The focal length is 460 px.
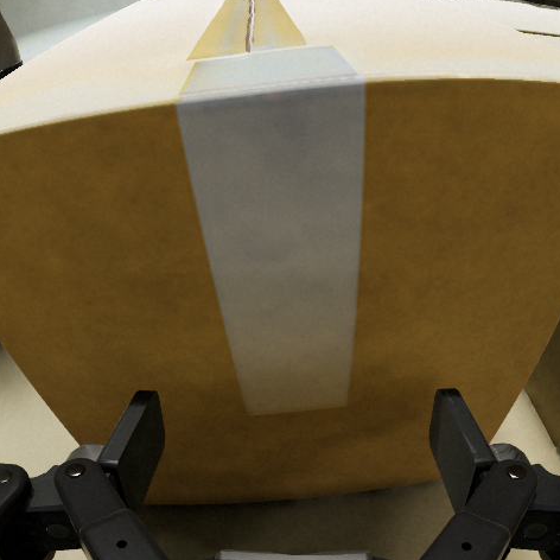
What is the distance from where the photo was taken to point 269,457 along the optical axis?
249mm

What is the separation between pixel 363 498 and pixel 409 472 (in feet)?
0.13

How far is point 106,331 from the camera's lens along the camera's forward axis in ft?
0.56

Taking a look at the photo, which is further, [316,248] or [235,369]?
[235,369]

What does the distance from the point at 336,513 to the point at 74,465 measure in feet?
0.81

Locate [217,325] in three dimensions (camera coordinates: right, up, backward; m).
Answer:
(-0.024, -0.017, -0.171)

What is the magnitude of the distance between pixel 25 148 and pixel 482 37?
0.17 metres

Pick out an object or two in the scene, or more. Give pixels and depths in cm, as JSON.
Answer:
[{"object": "orange-brown cardboard box", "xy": [370, 211], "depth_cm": 14.0}]

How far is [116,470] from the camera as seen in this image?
0.328 ft

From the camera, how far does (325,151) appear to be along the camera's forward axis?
12.4 centimetres

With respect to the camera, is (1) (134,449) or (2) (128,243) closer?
(1) (134,449)

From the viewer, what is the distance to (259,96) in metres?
0.11

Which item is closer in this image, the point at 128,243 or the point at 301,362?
the point at 128,243

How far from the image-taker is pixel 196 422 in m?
0.22

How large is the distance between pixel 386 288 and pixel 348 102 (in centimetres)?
7.3

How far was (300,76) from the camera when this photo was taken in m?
0.12

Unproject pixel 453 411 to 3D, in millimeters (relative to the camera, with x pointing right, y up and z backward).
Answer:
(48, -37, -117)

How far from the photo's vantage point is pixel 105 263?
148mm
